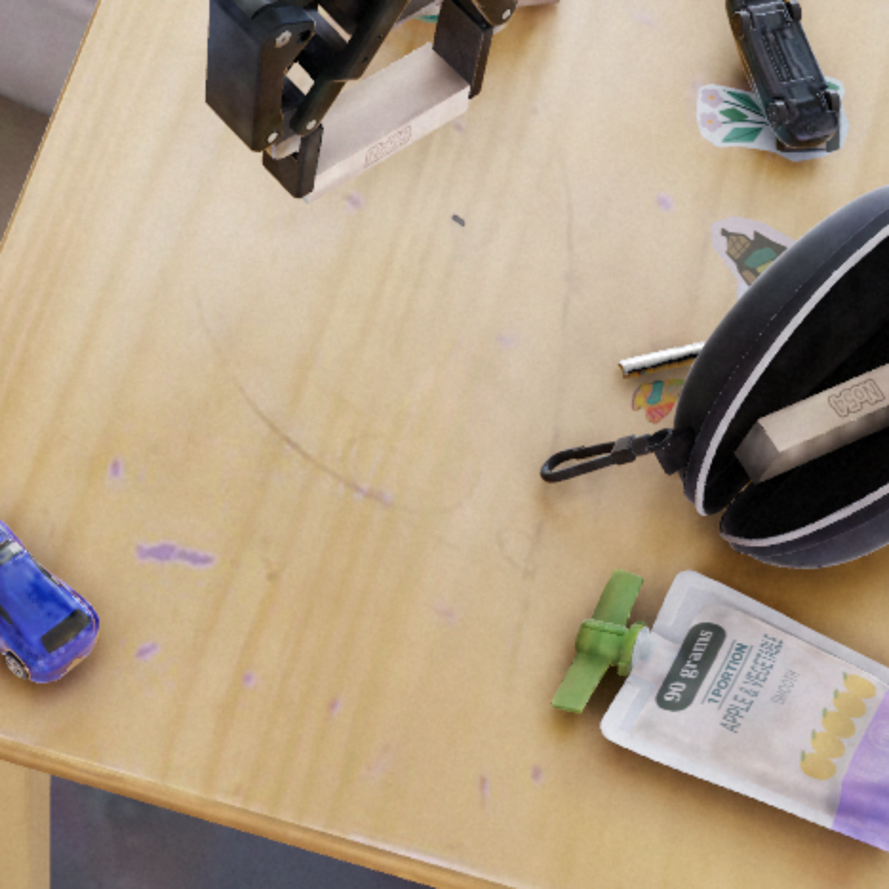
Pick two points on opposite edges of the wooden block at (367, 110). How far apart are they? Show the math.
Physical size ≈ 2.8 cm
Edges: (353, 85), (393, 154)
Apparent size = sqrt((393 - 353)^2 + (154 - 85)^2) = 80 px
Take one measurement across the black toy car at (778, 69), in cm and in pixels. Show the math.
Physical size ≈ 2.7 cm
Edges: (748, 83), (814, 54)
Apparent size = sqrt((814 - 748)^2 + (83 - 54)^2) = 72 px
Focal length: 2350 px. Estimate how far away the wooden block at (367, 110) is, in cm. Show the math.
Depth = focal length * physical size / apparent size = 2350 * 2.8 / 80 = 82.2 cm
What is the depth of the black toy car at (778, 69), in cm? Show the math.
Depth = focal length * physical size / apparent size = 2350 * 2.7 / 72 = 88.1 cm
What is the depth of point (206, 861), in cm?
136.2
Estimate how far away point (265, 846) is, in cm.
136.9
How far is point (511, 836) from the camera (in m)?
0.798
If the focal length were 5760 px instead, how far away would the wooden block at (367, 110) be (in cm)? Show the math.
Depth = focal length * physical size / apparent size = 5760 * 2.8 / 80 = 201.6 cm
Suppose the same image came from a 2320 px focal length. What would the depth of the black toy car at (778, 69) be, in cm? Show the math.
Depth = focal length * physical size / apparent size = 2320 * 2.7 / 72 = 87.0 cm
